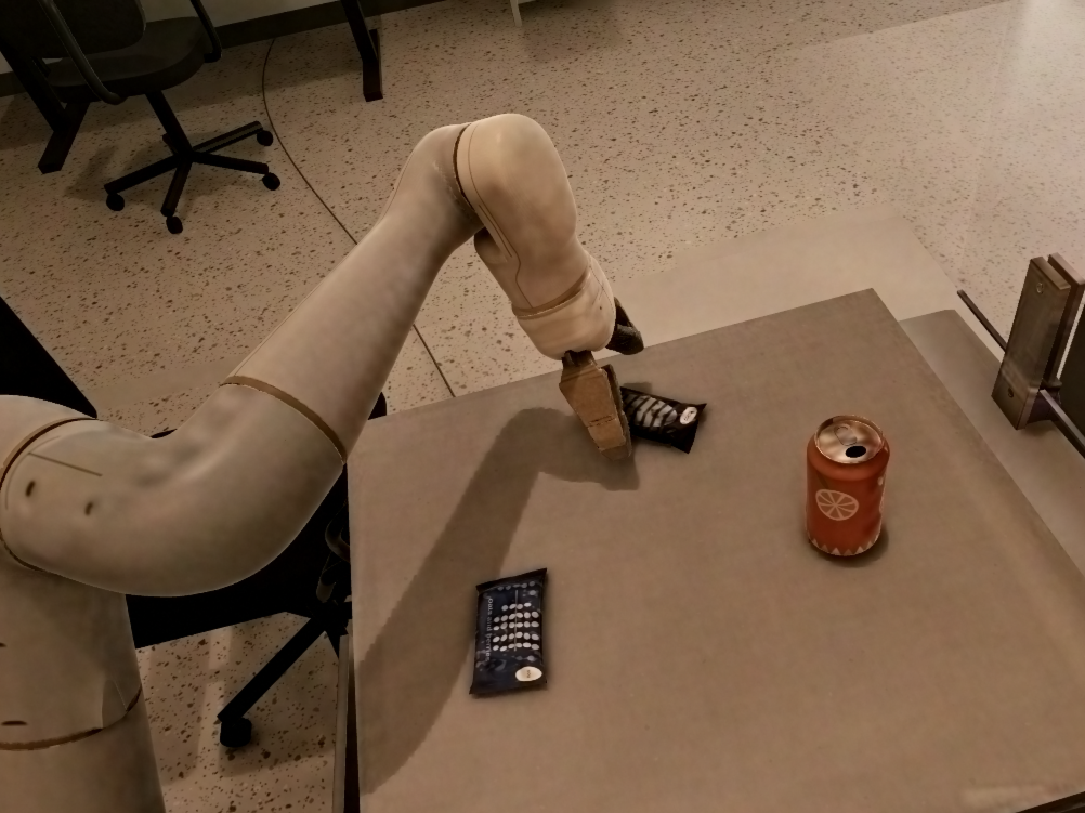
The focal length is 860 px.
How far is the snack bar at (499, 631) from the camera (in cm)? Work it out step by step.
True span ≈ 6.0 cm
Edge pixels: (475, 631), (542, 631)
Span in the image = 542 - 475 = 67 px
Distance from the camera = focal length × true span / span in the image = 860 × 6.0 / 67 = 77.0 cm
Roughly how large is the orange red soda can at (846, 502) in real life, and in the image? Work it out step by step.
True span ≈ 12.8 cm
Edge pixels: (845, 555), (849, 414)
Span in the image = √((849 - 845)² + (555 - 414)²) = 141 px
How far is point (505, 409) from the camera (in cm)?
95.7
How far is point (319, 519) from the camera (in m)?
1.388
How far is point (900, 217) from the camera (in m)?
2.556
